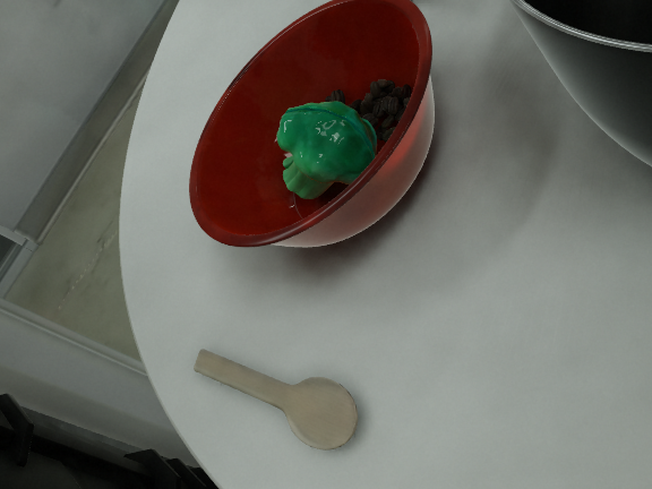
The camera is separated from the wooden spoon at [331, 410] by 330 mm.
The range from the camera to pixel [301, 92] is 437 mm.
From the viewpoint of this photo, the green broccoli at [331, 148] is 360 mm away.
The camera is separated from pixel [266, 46] by 425 mm.
The camera is separated from pixel [234, 445] by 361 mm.
The range from the camera to pixel [554, 320] is 286 mm.
